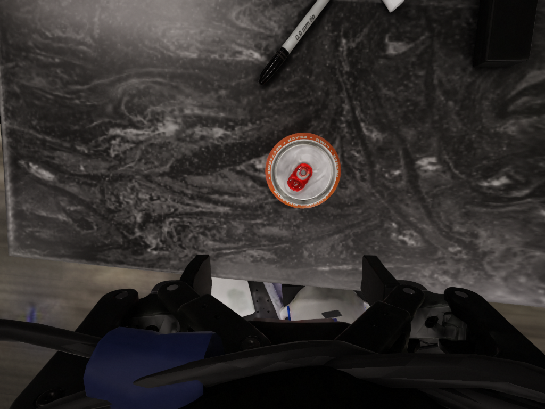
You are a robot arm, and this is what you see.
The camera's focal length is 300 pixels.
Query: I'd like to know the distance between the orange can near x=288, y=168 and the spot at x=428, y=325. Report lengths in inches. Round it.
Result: 6
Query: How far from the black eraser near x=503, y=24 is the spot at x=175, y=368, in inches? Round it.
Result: 18
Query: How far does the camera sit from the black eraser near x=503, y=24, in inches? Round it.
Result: 13
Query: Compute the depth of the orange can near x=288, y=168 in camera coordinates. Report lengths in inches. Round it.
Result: 10
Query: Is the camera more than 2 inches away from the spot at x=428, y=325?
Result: Yep
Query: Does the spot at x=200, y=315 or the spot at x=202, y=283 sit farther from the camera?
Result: spot at x=202, y=283
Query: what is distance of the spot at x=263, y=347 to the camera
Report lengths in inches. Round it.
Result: 2
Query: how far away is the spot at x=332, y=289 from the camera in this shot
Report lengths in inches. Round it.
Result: 22
